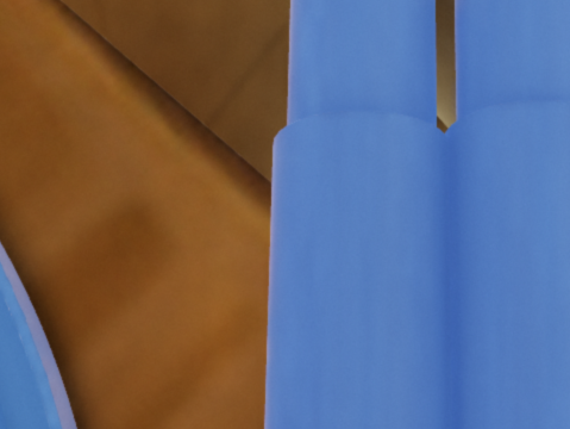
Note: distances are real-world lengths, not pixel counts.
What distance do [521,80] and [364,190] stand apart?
2.2cm

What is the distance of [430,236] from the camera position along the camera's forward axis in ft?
0.38

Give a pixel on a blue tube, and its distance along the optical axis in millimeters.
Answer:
(340, 237), 114 millimeters

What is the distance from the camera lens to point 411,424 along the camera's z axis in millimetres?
109

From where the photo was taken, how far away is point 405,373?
110 mm

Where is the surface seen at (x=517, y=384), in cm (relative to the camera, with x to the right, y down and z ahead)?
(2.4, 1.7, 10.8)

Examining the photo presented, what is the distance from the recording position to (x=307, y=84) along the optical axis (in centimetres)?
12.5

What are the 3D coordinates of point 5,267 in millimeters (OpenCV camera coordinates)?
(-50, 10, 197)

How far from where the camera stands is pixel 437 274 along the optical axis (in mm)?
116

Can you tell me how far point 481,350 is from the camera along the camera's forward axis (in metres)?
0.11

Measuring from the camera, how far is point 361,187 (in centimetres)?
11.6

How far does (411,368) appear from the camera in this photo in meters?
0.11
